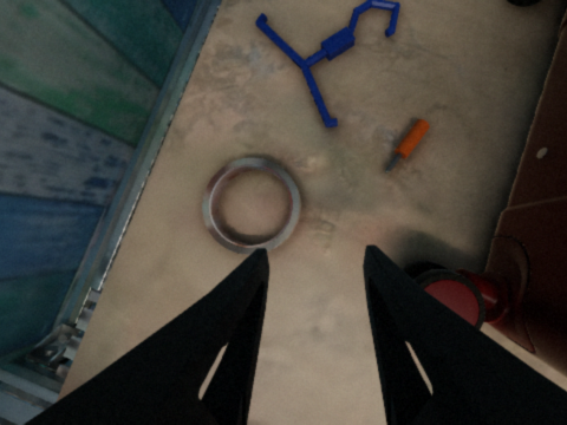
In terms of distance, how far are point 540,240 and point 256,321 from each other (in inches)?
7.32

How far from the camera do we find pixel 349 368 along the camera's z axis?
20.6 centimetres

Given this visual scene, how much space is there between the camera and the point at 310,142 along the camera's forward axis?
23.3 cm

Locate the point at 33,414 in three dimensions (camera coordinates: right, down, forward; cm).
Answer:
(-23.7, 19.8, 26.7)

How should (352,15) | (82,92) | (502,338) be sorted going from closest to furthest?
(502,338)
(352,15)
(82,92)

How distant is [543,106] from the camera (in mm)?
165

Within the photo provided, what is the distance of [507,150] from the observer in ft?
0.634

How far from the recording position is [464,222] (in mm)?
196

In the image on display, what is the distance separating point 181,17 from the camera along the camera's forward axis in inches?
12.29

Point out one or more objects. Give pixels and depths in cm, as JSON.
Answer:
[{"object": "ring", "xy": [251, 164], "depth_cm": 22.6}, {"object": "orange cylinder", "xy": [401, 150], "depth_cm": 20.1}, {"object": "hanger", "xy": [330, 51], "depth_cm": 22.7}]

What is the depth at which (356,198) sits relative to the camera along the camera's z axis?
21.9cm

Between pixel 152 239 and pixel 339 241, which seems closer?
pixel 339 241

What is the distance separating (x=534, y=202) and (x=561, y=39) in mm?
170

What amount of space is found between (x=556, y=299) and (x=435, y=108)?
18.9 centimetres

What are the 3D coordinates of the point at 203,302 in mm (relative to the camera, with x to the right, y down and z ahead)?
(-20, 24, 65)

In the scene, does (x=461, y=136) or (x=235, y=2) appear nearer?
(x=461, y=136)

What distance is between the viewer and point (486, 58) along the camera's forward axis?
0.205 meters

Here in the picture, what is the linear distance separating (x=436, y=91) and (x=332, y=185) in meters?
0.146
